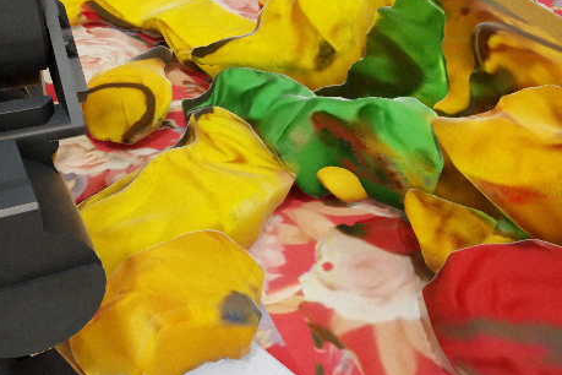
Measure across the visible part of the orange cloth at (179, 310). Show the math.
True span ≈ 14.2 cm
Endpoints: (84, 371), (258, 261)
Apparent span = √((258 − 84)² + (371 − 261)²) = 206 px
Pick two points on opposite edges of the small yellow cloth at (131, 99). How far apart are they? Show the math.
True span ≈ 10.3 cm
Endpoints: (84, 120), (170, 83)
Apparent span = √((170 − 84)² + (120 − 83)²) = 94 px
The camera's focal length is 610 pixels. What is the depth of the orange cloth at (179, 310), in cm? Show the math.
Depth = focal length × true span ÷ apparent span = 610 × 14.2 ÷ 206 = 42.0 cm
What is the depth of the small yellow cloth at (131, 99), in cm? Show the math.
Depth = focal length × true span ÷ apparent span = 610 × 10.3 ÷ 94 = 66.8 cm
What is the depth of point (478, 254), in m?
0.503
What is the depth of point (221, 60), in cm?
67.5
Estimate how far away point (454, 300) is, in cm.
48.2
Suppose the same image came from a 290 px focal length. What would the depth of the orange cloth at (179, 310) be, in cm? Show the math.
Depth = focal length × true span ÷ apparent span = 290 × 14.2 ÷ 206 = 20.0 cm
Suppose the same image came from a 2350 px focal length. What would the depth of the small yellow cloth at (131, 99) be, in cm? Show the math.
Depth = focal length × true span ÷ apparent span = 2350 × 10.3 ÷ 94 = 257.5 cm
